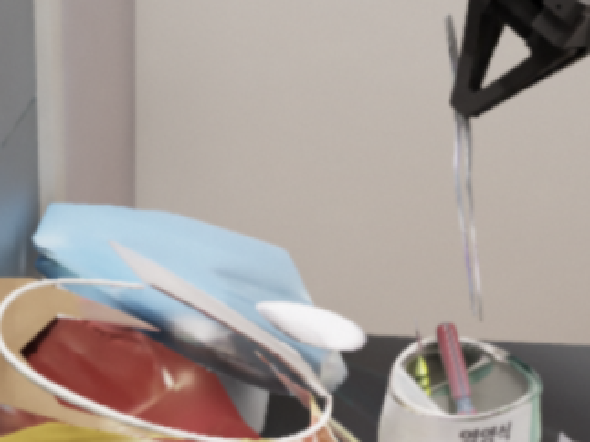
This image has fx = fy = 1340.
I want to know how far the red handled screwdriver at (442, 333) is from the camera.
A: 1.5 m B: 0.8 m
B

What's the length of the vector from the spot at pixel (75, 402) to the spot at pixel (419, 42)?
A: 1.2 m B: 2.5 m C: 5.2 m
A

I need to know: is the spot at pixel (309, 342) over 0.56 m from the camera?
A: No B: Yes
B

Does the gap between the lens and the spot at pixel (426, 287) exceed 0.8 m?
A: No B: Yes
B

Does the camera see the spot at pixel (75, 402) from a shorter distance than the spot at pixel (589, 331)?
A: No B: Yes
B

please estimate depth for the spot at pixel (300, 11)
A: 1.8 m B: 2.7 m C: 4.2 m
A

